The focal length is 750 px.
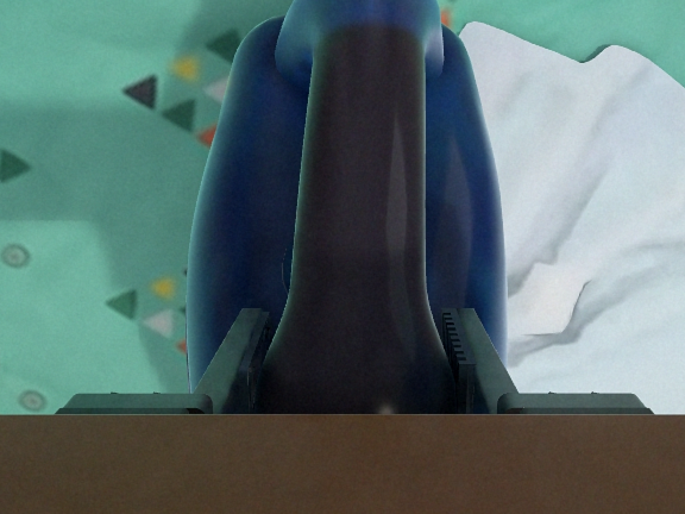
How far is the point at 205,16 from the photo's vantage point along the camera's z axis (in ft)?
1.206

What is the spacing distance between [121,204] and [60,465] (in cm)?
30.6

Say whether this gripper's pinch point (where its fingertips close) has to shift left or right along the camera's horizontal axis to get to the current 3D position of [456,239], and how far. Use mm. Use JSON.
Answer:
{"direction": "right", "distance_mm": 32}

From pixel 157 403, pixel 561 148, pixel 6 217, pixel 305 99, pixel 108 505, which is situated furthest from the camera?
pixel 6 217

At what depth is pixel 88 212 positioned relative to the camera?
0.402 m

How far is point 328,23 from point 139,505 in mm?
150

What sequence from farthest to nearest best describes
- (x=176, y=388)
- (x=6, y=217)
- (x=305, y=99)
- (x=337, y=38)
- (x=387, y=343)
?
(x=176, y=388), (x=6, y=217), (x=305, y=99), (x=337, y=38), (x=387, y=343)

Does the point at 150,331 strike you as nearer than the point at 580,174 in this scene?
No

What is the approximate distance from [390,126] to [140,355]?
0.949 feet

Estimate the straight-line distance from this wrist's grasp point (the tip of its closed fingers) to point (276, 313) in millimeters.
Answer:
29

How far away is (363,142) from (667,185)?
0.855 feet

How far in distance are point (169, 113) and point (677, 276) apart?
0.283 metres

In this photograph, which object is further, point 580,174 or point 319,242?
point 580,174

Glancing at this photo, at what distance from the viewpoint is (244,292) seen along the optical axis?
0.229m

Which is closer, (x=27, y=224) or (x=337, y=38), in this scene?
(x=337, y=38)

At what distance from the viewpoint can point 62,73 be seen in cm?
37.8

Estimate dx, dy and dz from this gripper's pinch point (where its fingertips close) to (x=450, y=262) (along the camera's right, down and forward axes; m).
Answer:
(0.030, -0.024, 0.024)

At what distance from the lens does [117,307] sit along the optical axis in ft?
1.377

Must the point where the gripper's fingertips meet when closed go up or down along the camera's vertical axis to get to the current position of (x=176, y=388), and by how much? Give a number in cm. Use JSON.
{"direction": "down", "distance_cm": 5.0}

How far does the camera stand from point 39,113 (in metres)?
0.385

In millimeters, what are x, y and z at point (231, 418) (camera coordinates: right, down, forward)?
(-18, 26, 123)

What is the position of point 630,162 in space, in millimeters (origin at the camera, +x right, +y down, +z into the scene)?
(149, -49, 383)

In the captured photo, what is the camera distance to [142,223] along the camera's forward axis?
0.403 meters

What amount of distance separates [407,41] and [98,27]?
22.4 centimetres

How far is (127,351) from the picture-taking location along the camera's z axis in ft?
1.405

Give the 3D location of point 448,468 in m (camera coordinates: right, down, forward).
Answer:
(0.015, 0.030, 0.107)

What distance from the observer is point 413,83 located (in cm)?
19.5
